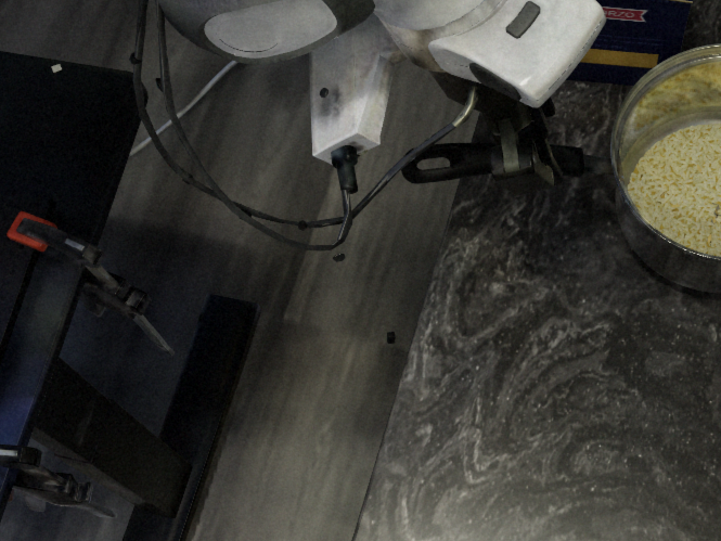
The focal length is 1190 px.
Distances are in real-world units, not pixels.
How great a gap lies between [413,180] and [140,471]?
840 millimetres

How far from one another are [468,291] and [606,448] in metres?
0.165

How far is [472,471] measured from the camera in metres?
0.882

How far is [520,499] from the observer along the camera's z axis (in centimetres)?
86.9

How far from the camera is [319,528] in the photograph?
1758 millimetres

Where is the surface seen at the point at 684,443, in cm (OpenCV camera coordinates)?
(24.0, 12.9, 86.9)

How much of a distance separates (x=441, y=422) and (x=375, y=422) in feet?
3.020

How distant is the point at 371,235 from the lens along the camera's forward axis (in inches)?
76.29

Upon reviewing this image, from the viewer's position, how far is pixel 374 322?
6.159 feet

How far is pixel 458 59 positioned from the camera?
65.0 cm

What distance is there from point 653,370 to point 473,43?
0.359 metres

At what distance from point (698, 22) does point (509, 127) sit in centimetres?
35.4

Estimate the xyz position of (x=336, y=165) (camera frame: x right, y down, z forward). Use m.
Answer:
(-0.014, -0.061, 0.699)

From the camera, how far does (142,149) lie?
2059 mm

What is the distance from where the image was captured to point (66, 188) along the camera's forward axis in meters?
1.128

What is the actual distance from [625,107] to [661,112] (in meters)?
0.072

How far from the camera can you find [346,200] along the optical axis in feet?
2.277

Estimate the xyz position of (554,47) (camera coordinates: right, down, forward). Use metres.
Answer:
(0.102, -0.117, 0.631)
